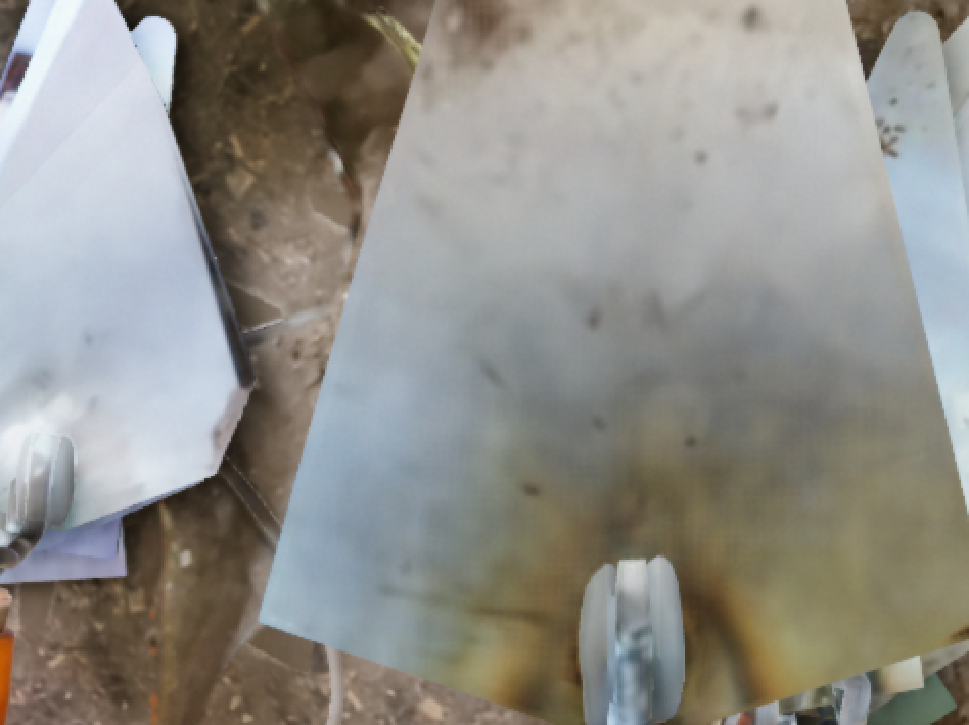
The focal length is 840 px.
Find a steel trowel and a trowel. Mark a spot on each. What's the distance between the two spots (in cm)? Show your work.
Steel trowel: pixel (583, 456), depth: about 14.8 cm
Trowel: pixel (93, 227), depth: about 30.5 cm
Offset across the image: about 19.4 cm
Depth offset = 30.5 - 14.8 = 15.7 cm
Straight-line distance = sqrt(offset across the image^2 + depth offset^2) = sqrt(19.4^2 + 15.7^2) = 25.0 cm
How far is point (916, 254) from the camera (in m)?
0.277
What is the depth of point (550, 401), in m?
0.145
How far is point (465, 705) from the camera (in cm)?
33.7
